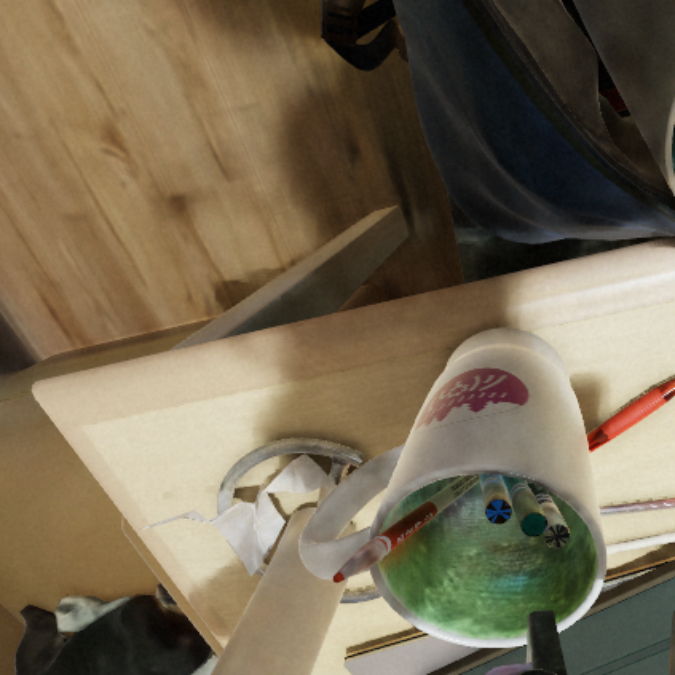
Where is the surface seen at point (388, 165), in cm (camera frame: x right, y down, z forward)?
(11.6, -26.4, 106.4)

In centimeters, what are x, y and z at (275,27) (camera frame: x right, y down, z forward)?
(-4.6, -42.7, 106.1)

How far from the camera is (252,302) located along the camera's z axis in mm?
601

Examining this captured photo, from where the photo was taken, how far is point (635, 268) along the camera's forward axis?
0.907ft

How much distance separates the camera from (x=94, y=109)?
1197 mm

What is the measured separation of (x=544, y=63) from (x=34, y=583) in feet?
3.29

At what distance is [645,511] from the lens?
304 mm

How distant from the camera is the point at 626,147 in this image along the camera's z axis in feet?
0.82

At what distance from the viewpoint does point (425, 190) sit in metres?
1.06

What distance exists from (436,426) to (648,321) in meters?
0.15

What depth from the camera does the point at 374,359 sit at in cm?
33.6

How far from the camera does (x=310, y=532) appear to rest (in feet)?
0.80
